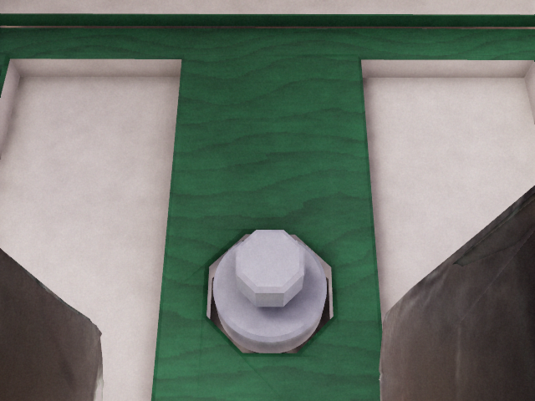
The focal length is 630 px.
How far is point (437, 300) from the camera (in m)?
0.062
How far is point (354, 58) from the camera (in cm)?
17.7
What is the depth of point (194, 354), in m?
0.138
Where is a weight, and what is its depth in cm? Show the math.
Position in the image: (264, 317)
Edge pixels: (228, 251), (311, 334)
Size in the image = √((311 − 228)² + (334 − 251)²) = 117 px
True size ≈ 2.7 cm
Depth = focal length × true size / size in the image = 630 × 2.7 / 117 = 14.5 cm
